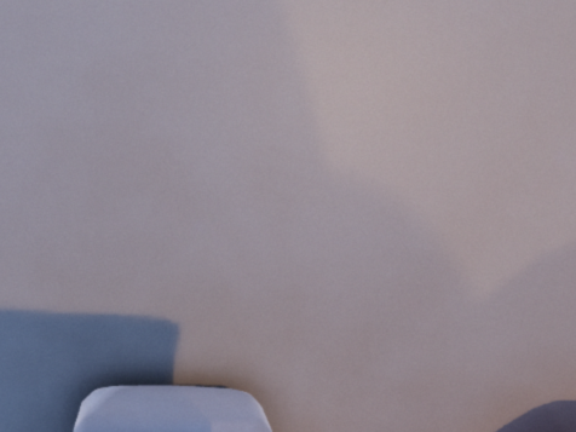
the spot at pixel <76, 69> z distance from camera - 15.9 cm
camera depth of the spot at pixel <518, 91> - 19.2 cm
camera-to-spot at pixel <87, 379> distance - 16.7 cm
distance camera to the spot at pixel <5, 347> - 16.0 cm
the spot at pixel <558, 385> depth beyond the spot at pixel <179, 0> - 4.4 cm
